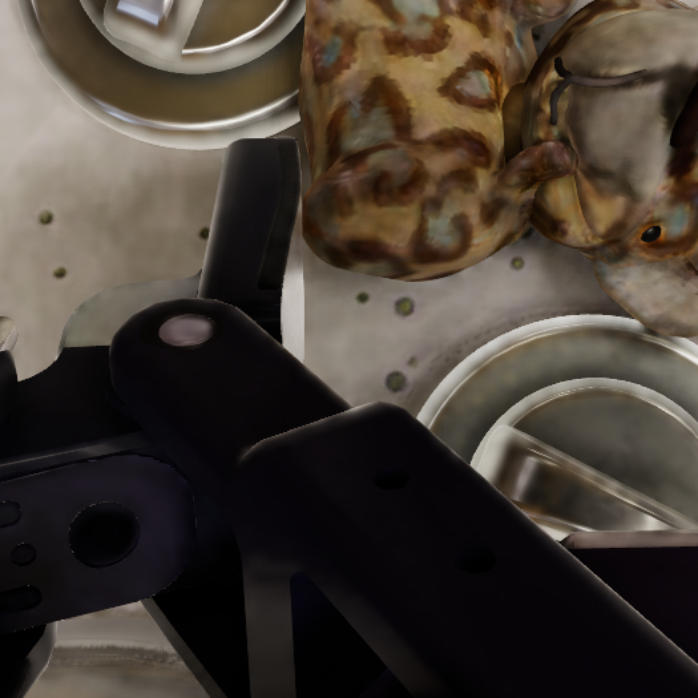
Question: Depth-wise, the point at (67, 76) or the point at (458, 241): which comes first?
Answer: point at (458, 241)

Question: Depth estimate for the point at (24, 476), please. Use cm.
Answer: 11.4

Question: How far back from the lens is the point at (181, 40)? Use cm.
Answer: 20.4

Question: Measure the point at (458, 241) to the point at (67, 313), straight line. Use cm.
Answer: 6.3

